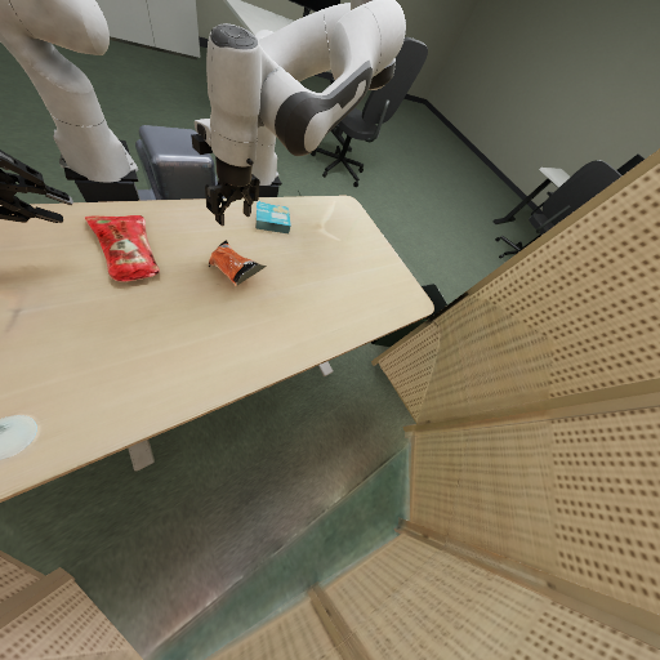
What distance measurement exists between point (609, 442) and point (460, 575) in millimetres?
614

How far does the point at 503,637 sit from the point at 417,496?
644mm

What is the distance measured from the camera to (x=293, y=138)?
1.481 ft

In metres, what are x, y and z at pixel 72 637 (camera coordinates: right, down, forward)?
(-0.708, 0.847, 0.655)

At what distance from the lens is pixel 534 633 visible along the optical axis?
21.65 inches

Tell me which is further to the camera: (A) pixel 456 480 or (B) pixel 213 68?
(A) pixel 456 480

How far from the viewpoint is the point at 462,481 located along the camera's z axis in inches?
39.38

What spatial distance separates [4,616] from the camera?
1.957 feet

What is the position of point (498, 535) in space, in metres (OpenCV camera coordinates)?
(0.565, 0.691, 0.800)

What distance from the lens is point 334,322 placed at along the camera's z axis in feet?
2.54

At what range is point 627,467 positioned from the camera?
59.9 centimetres

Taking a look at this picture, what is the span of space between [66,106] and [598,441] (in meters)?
1.64

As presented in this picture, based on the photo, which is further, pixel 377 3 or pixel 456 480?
pixel 456 480

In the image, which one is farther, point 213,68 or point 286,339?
point 286,339

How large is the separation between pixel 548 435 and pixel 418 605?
2.209 ft

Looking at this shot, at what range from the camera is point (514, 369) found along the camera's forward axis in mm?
872

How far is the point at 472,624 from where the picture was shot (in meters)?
0.62
